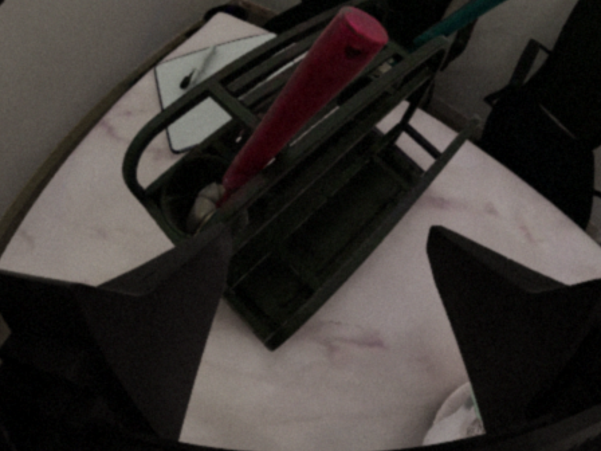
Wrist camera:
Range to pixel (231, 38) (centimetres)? 57.1 centimetres
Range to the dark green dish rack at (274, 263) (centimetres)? 42.9 centimetres
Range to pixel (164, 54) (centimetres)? 141.6 centimetres
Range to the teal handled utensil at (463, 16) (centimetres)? 25.1 centimetres
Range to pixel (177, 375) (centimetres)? 7.3 centimetres
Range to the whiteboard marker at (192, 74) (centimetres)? 50.6 centimetres
